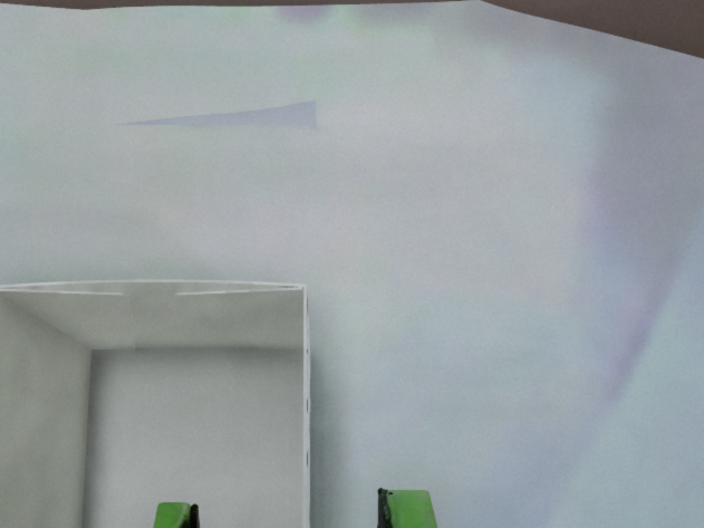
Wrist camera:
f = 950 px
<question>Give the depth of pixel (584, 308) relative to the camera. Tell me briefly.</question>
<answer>The depth of pixel (584, 308) is 20.5 cm.</answer>
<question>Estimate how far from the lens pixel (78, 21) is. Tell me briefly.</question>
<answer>Looking through the camera, pixel (78, 21) is about 19.1 cm away.</answer>
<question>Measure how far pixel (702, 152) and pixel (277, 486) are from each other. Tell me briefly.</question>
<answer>In the real scene, pixel (702, 152) and pixel (277, 486) are separated by 10.7 cm, point to point.</answer>
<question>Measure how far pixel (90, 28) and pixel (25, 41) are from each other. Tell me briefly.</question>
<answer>A string stretched from pixel (90, 28) to pixel (25, 41) would measure 1.4 cm.</answer>
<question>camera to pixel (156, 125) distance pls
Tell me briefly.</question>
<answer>From where the picture was taken, pixel (156, 125) is about 19.6 cm away.</answer>
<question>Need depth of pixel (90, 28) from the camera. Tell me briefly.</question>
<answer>The range from the camera to pixel (90, 28) is 19.1 cm.</answer>
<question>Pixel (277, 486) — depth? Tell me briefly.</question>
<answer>Pixel (277, 486) appears at a camera distance of 19.7 cm.</answer>
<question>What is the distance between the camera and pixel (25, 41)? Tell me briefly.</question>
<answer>Pixel (25, 41) lies at roughly 19.2 cm from the camera.</answer>
